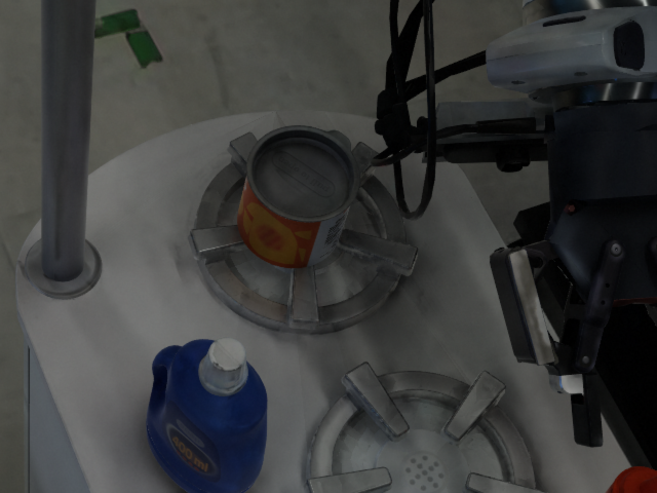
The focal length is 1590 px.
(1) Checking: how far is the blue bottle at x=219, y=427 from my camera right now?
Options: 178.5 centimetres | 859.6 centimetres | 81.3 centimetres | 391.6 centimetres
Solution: 81.3 centimetres
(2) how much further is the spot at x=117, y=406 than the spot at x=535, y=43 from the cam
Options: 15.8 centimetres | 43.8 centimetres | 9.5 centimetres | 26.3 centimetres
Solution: 15.8 centimetres
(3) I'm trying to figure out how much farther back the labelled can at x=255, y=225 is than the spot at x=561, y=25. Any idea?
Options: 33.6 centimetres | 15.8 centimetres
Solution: 15.8 centimetres
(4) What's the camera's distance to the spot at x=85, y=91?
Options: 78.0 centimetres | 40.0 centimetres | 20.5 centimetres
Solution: 78.0 centimetres
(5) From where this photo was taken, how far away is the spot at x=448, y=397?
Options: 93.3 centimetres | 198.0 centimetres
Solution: 93.3 centimetres
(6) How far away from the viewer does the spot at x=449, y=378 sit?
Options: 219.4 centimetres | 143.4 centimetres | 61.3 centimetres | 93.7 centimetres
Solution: 93.7 centimetres
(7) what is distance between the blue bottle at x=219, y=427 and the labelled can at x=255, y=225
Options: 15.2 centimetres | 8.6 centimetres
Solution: 15.2 centimetres
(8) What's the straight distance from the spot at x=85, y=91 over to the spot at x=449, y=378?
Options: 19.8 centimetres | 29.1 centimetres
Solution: 29.1 centimetres
